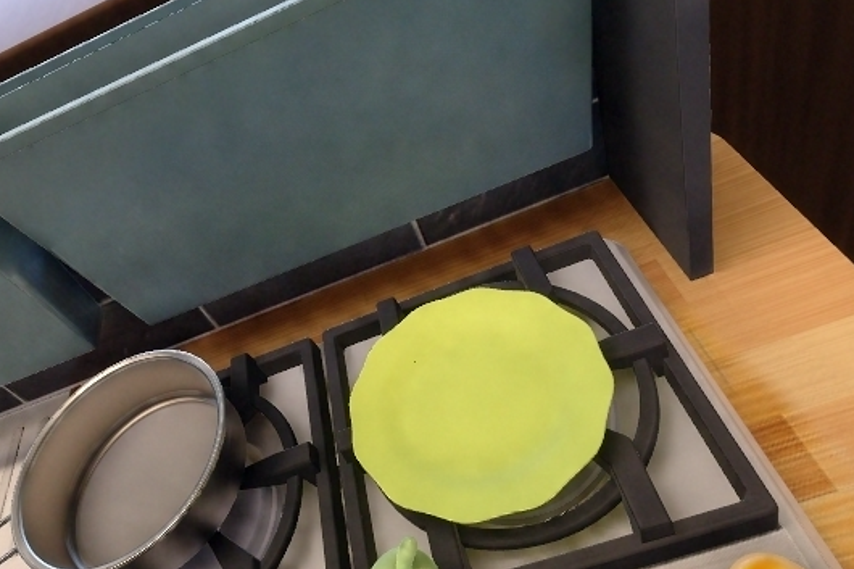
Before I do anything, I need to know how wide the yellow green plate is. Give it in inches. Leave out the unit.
3.8
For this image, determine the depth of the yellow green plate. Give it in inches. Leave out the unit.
9.3
